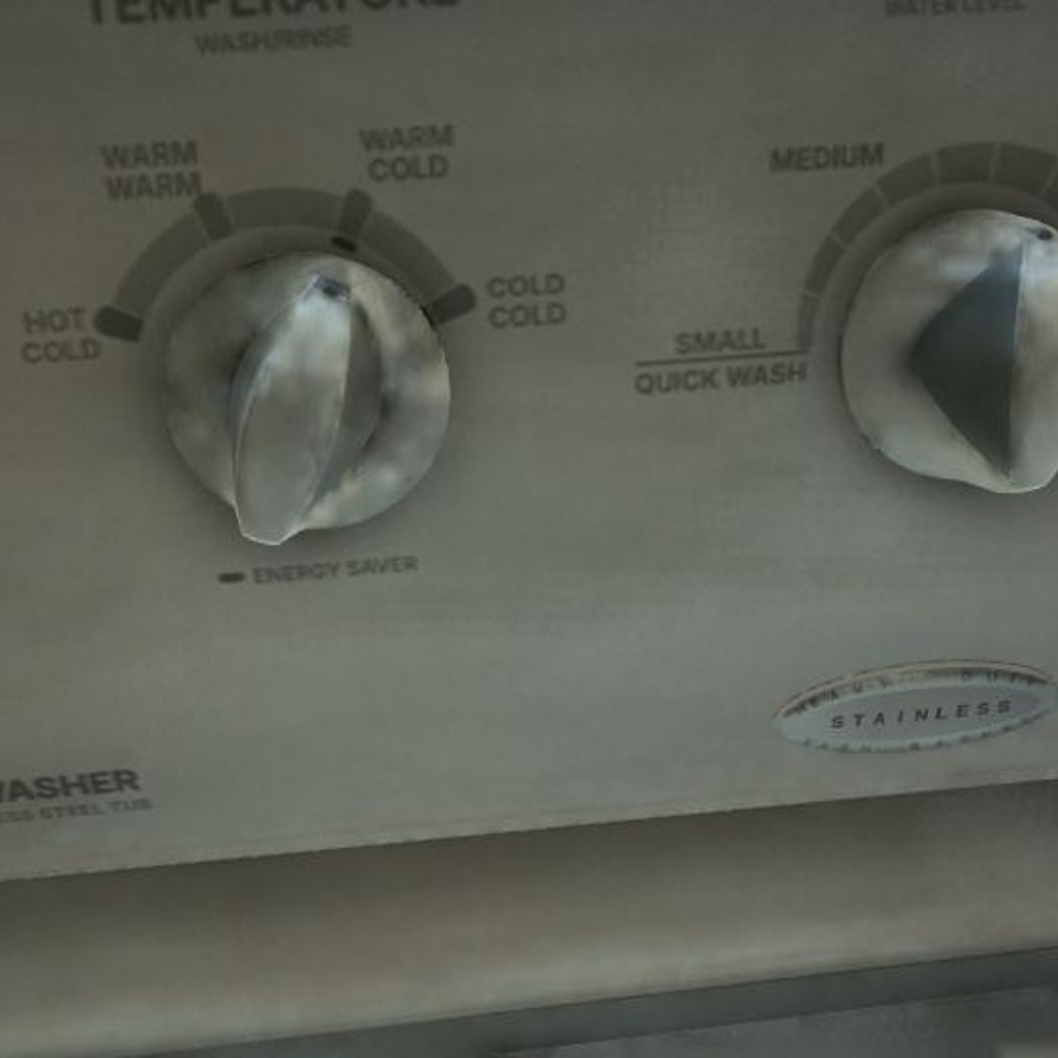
1. How much jaw opening does the temperature knob seen at (349, 377) require in cm? Roughly is fine. Leave out the unit.
4
2. How much is the distance from the load size knob seen at (1040, 325) to the temperature knob seen at (349, 377) in cm? Roughly is fine. Leave out the unit.
9
